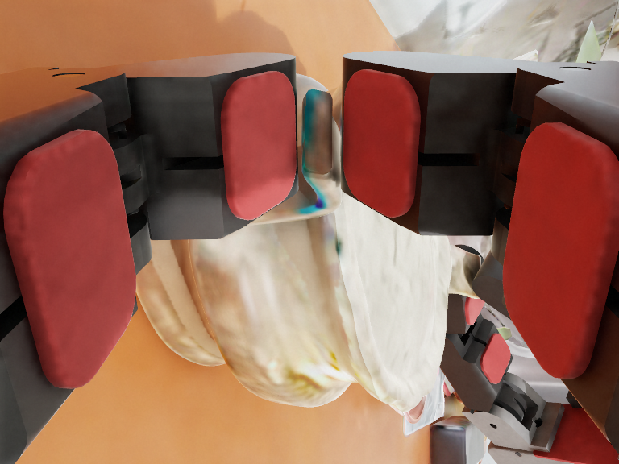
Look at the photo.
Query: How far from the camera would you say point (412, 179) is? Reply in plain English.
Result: Close to 12.2 centimetres.
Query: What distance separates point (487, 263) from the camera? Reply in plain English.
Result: The camera is 32.2 centimetres from point (487, 263).
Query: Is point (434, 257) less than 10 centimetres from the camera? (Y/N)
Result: N
